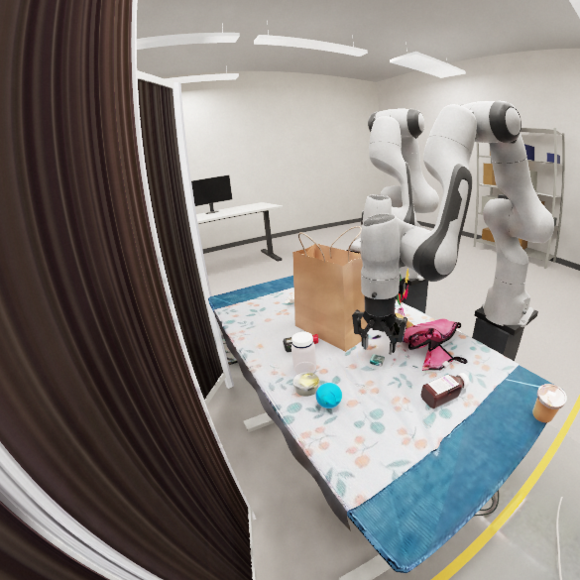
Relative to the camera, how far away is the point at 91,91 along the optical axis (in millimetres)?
277

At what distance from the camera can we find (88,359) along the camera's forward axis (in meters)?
0.268

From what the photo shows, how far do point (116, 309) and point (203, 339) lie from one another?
1.234 m

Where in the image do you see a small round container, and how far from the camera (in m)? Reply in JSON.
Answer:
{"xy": [307, 387], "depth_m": 0.671}

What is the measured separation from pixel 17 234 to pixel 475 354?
0.946 m

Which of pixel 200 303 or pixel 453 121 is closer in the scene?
pixel 453 121

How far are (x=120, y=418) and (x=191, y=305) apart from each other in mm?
1182

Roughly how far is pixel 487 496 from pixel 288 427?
0.423m

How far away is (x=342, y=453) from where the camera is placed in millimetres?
514

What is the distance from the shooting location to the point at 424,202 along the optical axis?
105.9cm

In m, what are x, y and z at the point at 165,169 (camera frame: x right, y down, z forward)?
(-0.565, -0.541, 1.203)

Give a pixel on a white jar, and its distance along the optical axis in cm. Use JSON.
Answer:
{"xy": [308, 362], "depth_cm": 73.4}

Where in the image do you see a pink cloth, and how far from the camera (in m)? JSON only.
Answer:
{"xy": [439, 355], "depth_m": 0.728}

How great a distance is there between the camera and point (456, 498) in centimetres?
37.3

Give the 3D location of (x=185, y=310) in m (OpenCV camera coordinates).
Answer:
(-0.504, 0.101, 1.398)

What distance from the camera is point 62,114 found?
0.225 metres

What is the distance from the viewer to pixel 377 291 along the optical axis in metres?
0.639

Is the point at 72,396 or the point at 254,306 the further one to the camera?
the point at 254,306

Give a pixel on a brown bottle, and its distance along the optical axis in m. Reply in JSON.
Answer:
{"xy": [438, 391], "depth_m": 0.570}

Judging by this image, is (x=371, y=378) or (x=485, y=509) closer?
(x=371, y=378)

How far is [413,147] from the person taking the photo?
39.29 inches
